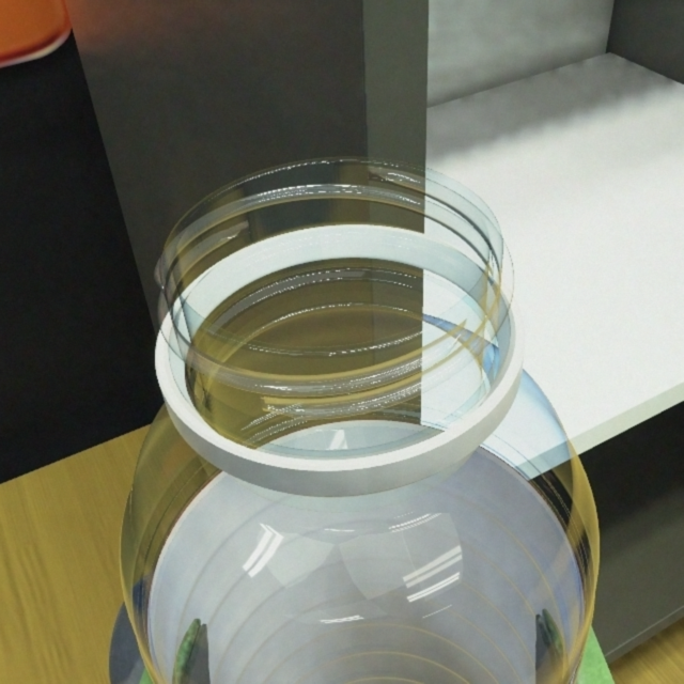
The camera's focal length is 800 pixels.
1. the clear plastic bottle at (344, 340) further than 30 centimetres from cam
no
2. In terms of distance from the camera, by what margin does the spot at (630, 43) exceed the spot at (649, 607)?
10.7 centimetres
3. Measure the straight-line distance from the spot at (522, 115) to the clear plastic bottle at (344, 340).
45.0 centimetres
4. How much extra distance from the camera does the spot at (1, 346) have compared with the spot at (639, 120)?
18.0 centimetres
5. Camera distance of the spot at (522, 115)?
53.7 centimetres
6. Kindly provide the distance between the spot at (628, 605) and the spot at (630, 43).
39.6 centimetres
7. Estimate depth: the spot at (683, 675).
58.0 centimetres
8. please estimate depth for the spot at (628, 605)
48.3 centimetres
